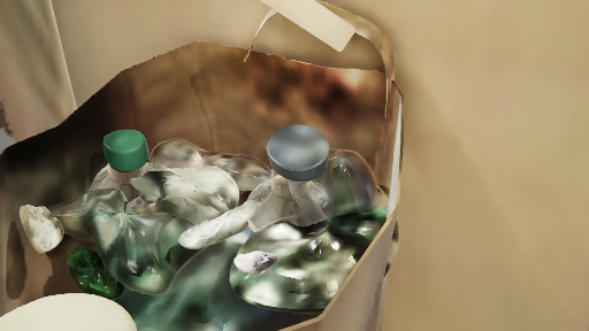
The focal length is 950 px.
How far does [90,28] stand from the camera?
0.780 metres

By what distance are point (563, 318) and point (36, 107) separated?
1.496 ft

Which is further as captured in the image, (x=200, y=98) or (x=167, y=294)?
(x=200, y=98)

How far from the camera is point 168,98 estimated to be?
2.431 ft

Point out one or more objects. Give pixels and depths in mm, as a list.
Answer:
- bottle (310, 193): 671 mm

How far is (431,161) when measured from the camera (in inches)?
28.71

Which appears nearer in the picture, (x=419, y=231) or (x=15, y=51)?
(x=15, y=51)

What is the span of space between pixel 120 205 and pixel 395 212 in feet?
0.628

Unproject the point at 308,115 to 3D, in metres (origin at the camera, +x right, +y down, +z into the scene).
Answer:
(0.011, -0.038, 0.726)

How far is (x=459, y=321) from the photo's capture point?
0.831m

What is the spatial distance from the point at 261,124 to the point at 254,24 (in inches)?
3.45

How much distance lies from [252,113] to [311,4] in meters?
0.131

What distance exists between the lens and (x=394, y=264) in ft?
2.685

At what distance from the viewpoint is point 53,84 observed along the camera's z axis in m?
0.763

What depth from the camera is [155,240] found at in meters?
0.623

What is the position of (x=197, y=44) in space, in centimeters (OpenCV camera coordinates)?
(-7.4, -9.3, 72.8)

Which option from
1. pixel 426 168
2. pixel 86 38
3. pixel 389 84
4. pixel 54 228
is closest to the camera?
pixel 54 228

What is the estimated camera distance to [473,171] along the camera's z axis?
0.720m
